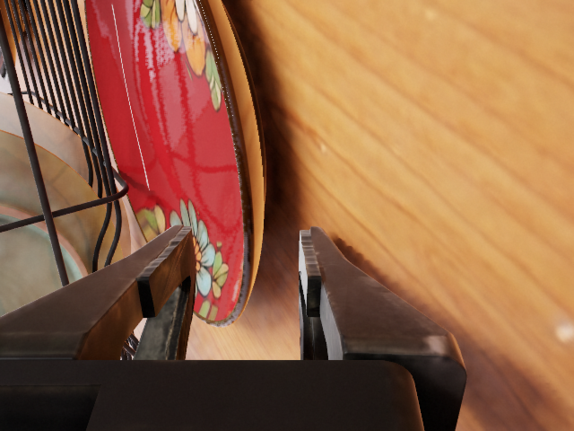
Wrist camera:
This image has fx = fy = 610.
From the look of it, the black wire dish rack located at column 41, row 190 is 23.7 cm from the camera.
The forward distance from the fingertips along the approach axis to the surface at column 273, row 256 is 3.1 cm.
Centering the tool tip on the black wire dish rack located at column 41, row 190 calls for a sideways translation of 8.5 cm left.
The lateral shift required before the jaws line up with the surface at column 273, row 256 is 0.6 cm right.
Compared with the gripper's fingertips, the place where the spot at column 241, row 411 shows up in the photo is lower.
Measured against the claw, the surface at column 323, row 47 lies right.
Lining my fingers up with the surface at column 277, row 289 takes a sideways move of 0.8 cm right.
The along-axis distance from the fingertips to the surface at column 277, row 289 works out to 2.8 cm.
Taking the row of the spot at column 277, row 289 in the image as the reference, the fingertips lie above it.
